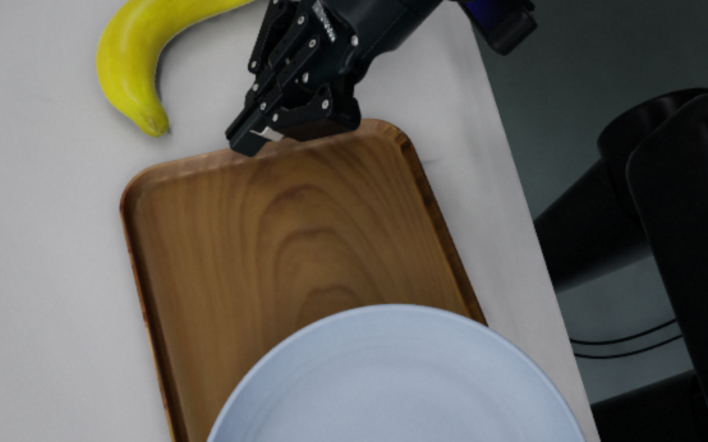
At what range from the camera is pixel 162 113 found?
18.44 inches

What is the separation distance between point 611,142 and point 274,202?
0.352 meters

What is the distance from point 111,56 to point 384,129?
0.685 ft

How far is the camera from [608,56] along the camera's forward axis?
5.206 feet

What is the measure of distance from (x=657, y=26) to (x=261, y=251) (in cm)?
156.0

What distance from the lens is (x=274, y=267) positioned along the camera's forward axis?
445mm

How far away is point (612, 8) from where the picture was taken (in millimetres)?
1655

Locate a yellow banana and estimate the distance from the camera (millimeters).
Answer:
(146,36), 475 millimeters

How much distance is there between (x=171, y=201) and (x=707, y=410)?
0.463 m

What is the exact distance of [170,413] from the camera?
386 millimetres

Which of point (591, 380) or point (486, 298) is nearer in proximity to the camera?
point (486, 298)

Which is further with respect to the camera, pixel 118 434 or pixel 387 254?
pixel 387 254

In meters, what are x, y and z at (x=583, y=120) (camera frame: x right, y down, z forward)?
(0.533, -0.233, 1.495)

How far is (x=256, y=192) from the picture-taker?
46.6 centimetres

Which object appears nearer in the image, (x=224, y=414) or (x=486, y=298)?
(x=224, y=414)

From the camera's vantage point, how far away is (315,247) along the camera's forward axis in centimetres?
45.6

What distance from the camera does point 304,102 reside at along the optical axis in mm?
432

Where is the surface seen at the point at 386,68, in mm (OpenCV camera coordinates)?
(27, -128, 536)
